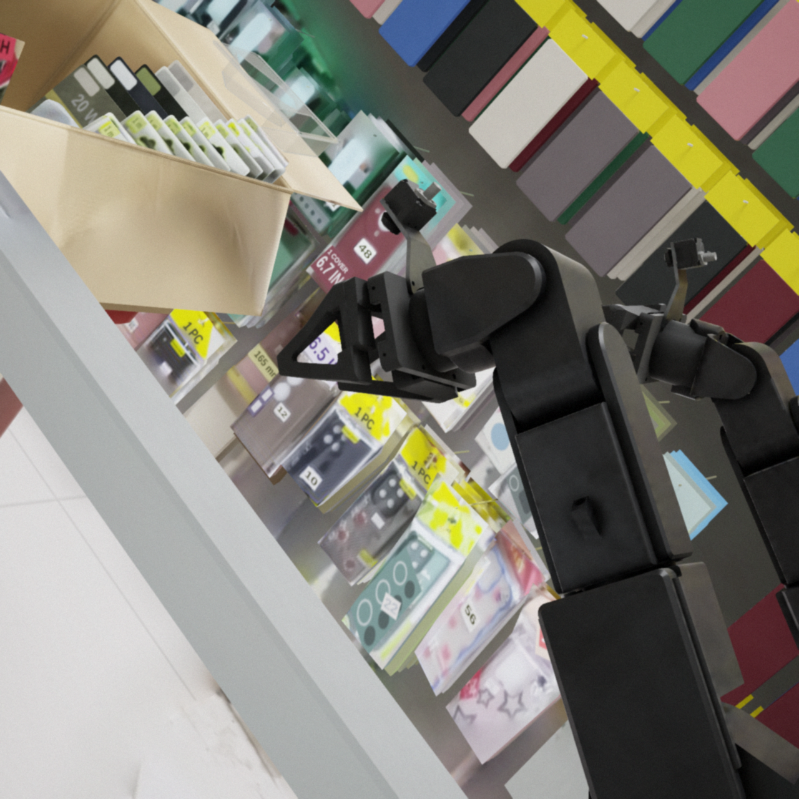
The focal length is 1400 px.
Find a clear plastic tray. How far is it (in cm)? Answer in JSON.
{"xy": [296, 138], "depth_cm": 143.9}
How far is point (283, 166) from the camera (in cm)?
137.2
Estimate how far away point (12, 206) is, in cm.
59.4
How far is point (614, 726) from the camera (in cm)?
77.6
